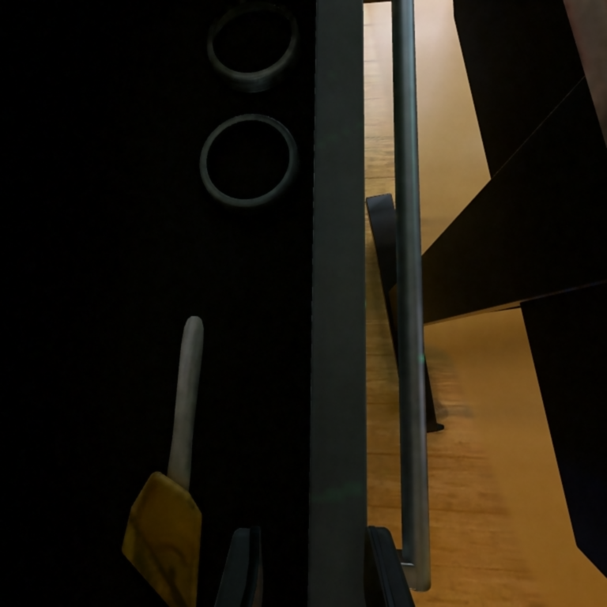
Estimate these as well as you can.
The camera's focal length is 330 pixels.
Query: Is the yellow spatula at x=166, y=540 or point x=338, y=311 the nearer one? Answer in JSON.
Result: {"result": "point x=338, y=311"}
Query: I'm trying to figure out how much farther back point x=388, y=5 is than the dark grey ring at x=258, y=207. Any idea (centimetres)? Answer in JSON.
Result: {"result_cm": 82.5}
Query: What depth would a depth sensor at the camera report for point x=381, y=236 (centimetres)? Answer in JSON.
Result: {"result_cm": 87.1}
Query: Compute the norm of the vector from point x=514, y=19 to the yellow spatula at x=166, y=540. [centimetres] Answer in JSON.
Result: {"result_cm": 46.4}
